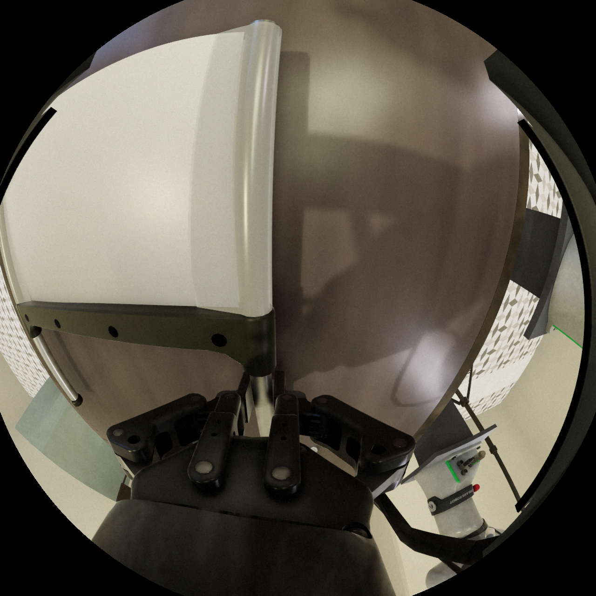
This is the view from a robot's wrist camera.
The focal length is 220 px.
1. Assess if point <116, 425> is at a larger distance from the camera than point <156, 288>.
Nope
2. From the camera, how far is point <349, 191>? No need to be exact. Reply in plain English.
About 11 centimeters from the camera.
3. Guess how far point <409, 135> is from the lens. No need to be exact. Reply in plain English.
I'd estimate 9 centimeters.
4. Give me the range from the camera to point <168, 439>. No need to be exact. Reply in plain English.
8 centimeters, roughly.
5. Guess how far point <326, 79> is from the lens. No need to be exact. Reply in plain English.
Point <326, 79> sits about 7 centimeters away.
